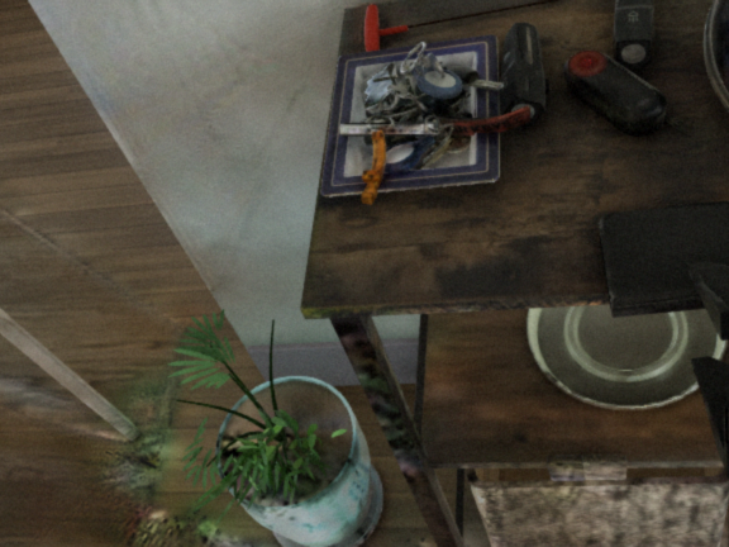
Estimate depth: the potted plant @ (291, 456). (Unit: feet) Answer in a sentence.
The distance from the camera to the potted plant @ (291, 456) is 4.2 feet.

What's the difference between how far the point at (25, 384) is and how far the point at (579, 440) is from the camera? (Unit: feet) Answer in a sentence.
The depth of the point at (25, 384) exceeds that of the point at (579, 440) by 2.5 feet.

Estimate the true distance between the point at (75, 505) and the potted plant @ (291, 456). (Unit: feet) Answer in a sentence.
A straight line from the point at (75, 505) to the potted plant @ (291, 456) would be 1.6 feet long.

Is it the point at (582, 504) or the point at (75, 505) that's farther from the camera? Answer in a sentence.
Measured from the camera, the farther of the point at (582, 504) and the point at (75, 505) is the point at (75, 505).

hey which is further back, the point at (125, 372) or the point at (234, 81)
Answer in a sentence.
Comparing how far the point at (125, 372) and the point at (234, 81) are from the camera, the farther is the point at (125, 372).

